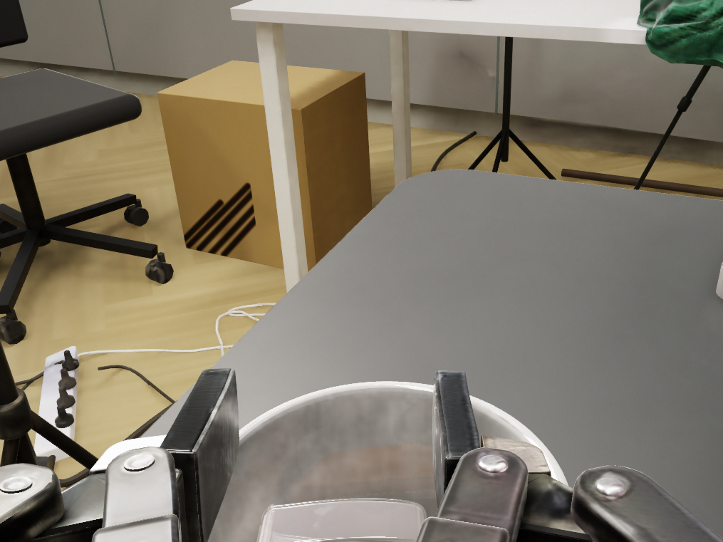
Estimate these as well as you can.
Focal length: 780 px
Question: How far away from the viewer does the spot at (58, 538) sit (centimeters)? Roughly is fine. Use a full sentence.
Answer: Relative to the camera, the spot at (58, 538) sits at a depth of 13 centimeters.

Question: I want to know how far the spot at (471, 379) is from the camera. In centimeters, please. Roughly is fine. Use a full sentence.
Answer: The spot at (471, 379) appears at a camera distance of 41 centimeters.

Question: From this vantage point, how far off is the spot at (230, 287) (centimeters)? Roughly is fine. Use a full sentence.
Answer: The estimated depth of the spot at (230, 287) from the camera is 201 centimeters.

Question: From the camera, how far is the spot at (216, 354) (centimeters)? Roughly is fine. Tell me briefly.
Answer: The spot at (216, 354) sits 175 centimeters from the camera.

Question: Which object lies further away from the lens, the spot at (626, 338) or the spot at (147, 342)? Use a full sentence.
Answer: Out of the spot at (626, 338) and the spot at (147, 342), the one further from the camera is the spot at (147, 342).

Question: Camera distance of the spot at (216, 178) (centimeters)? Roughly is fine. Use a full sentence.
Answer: Judging by eye, the spot at (216, 178) is 204 centimeters from the camera.

